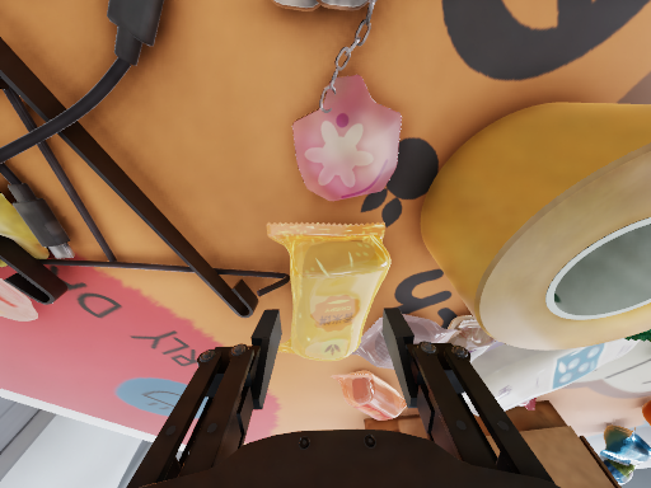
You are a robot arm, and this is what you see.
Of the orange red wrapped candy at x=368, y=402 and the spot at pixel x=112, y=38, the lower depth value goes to the spot at pixel x=112, y=38.
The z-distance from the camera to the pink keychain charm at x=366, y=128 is 78 mm.
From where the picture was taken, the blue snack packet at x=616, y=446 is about 245 mm away.
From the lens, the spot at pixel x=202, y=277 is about 101 mm away.
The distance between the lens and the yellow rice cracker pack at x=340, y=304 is 101 mm.
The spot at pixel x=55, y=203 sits 97 mm from the camera.
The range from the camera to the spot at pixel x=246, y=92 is 74 mm.
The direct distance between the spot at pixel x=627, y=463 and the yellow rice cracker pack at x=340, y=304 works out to 443 mm.
